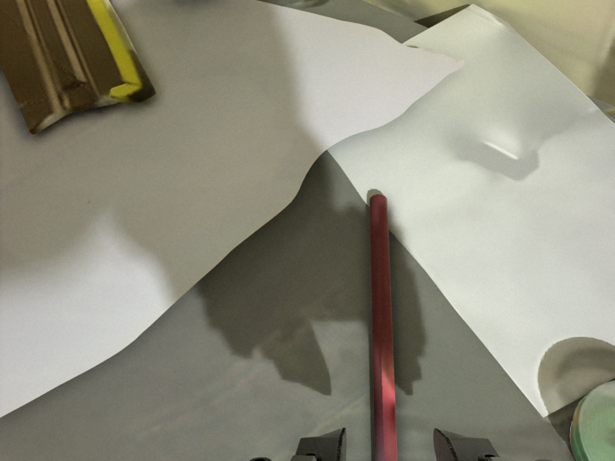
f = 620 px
The spot at x=611, y=296 lies at roughly 0.267 m from the camera.
The z-distance from the camera to the red pen seen at x=383, y=410 is 0.243 m.
The range from the camera to the spot at x=554, y=264 is 0.278 m.
Taking depth into account, the red pen seen at x=383, y=410 and the spot at x=554, y=264 are 0.105 m apart.
The spot at x=129, y=270 appears at a camera distance of 0.275 m.
